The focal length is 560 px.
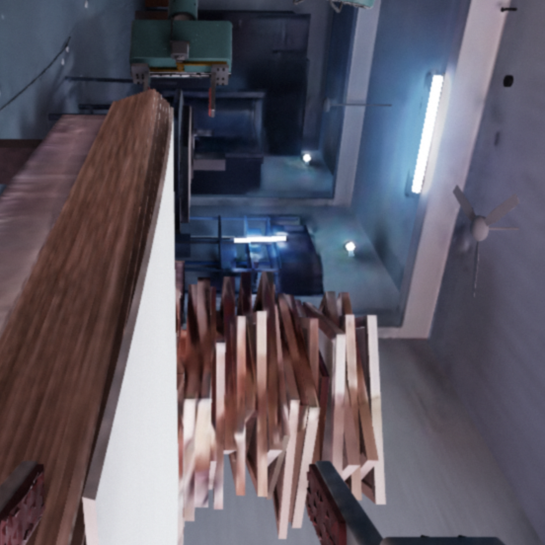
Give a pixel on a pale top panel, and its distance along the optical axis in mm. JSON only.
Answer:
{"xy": [148, 519], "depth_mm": 312}

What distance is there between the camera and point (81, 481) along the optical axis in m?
0.215

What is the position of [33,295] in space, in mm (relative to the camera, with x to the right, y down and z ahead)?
(-146, 14, 322)

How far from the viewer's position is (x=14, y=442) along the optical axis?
229mm

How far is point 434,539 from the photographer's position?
12.4cm

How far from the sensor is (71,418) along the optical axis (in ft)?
0.778

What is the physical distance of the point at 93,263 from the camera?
1.118ft

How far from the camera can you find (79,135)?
0.562m

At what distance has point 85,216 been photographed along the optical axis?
1.309 feet

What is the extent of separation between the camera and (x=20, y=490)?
0.520ft

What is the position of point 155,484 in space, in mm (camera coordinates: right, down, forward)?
(-77, 135, 358)
